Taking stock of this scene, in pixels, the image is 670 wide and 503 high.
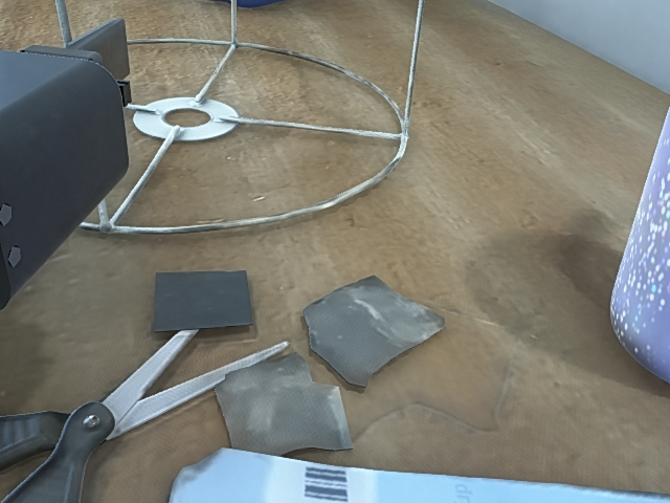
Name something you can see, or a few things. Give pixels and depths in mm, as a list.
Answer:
- worn grey sandpaper scrap (354, 316): 334 mm
- black-handled scissors (104, 421): 270 mm
- dark grey sandpaper rectangle (213, 305): 335 mm

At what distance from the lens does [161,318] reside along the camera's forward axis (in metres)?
0.32

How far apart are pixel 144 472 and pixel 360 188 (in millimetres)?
223

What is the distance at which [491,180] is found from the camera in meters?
0.47

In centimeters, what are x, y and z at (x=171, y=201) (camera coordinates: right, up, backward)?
(-9.6, 2.9, -41.9)

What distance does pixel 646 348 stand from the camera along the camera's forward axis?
1.027ft

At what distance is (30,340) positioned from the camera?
1.031 ft

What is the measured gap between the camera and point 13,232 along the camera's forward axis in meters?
0.17

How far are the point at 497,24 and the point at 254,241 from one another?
497 millimetres

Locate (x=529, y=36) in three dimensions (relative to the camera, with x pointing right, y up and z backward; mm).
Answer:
(202, 223, -741)

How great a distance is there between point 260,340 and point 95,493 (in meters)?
0.10

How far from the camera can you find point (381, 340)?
323 millimetres

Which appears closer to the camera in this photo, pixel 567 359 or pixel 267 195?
pixel 567 359

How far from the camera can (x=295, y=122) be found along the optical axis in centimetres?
52.4

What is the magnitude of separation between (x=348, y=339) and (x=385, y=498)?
8.9 cm

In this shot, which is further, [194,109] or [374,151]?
[194,109]

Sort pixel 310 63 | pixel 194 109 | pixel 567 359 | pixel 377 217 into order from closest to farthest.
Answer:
pixel 567 359, pixel 377 217, pixel 194 109, pixel 310 63

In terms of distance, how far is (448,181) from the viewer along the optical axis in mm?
463
